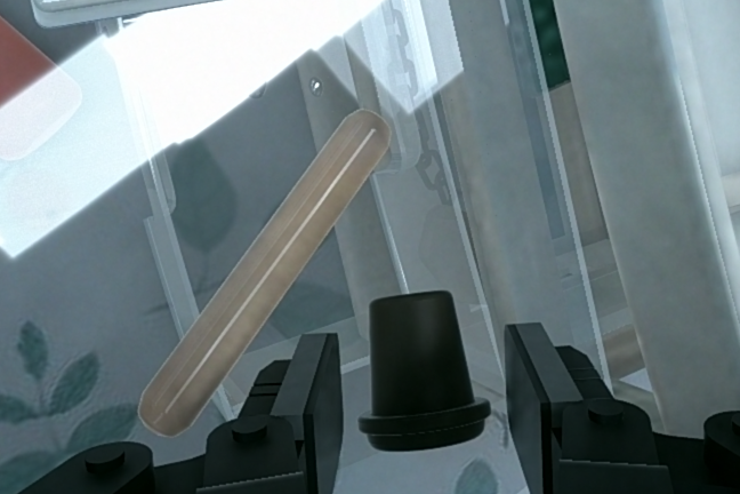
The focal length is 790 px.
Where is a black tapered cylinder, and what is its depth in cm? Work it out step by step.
Pixel: (433, 403)
Opposite edges: (408, 293), (428, 449)
Size in pixels = √((428 − 408)² + (449 − 293)²) = 157 px
Actual size ≈ 3.3 cm
Distance = focal length × actual size ÷ size in pixels = 790 × 3.3 ÷ 157 = 16.6 cm
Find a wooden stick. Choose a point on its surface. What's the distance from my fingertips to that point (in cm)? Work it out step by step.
Where the fingertips would meet: pixel (424, 388), depth ≈ 15.1 cm
Wooden stick: pixel (366, 143), depth ≈ 18.4 cm
Forward = object depth − fingertip depth = 18.4 − 15.1 = 3.3 cm
Right of the fingertips ≈ -1.3 cm
Down from the fingertips ≈ -4.6 cm
Distance = √(forward² + right² + down²) = √(3.3² + (-1.3)² + (-4.6)²) = 5.8 cm
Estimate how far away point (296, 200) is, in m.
0.179
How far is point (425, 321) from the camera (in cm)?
17.9
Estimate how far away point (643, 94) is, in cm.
13.4
